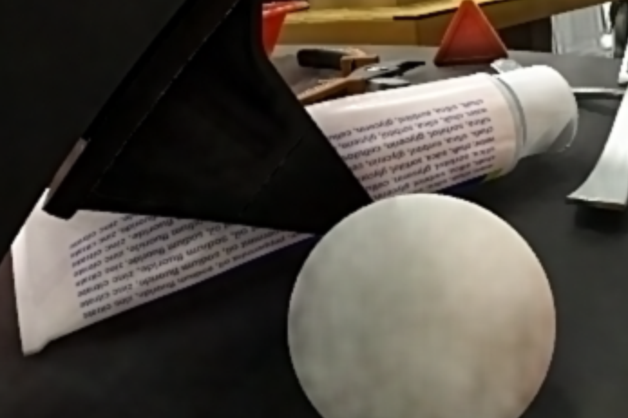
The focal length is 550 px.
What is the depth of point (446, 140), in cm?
14.9
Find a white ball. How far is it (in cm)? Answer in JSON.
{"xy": [426, 341], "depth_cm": 6.2}
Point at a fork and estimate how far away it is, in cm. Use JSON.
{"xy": [612, 167], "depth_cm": 16.5}
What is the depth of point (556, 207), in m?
0.15
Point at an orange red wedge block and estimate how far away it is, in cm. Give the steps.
Position in the image: (467, 28)
Edges: (434, 63), (490, 25)
Apparent size = sqrt((490 - 434)^2 + (63 - 25)^2) = 68 px
Physical size: about 4.4 cm
Depth = focal length * physical size / apparent size = 550 * 4.4 / 68 = 35.6 cm
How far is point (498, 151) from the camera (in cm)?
15.7
